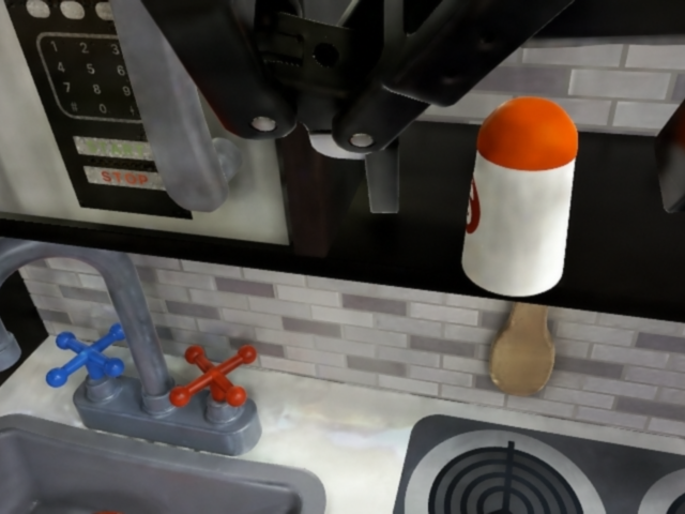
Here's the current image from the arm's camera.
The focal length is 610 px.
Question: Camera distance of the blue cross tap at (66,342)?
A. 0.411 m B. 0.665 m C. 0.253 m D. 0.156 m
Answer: A.

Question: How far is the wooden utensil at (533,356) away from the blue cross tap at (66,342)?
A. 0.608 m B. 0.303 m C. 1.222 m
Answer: B.

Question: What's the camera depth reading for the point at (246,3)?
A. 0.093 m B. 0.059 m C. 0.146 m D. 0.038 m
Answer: A.

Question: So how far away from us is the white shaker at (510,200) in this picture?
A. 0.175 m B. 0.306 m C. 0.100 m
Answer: A.

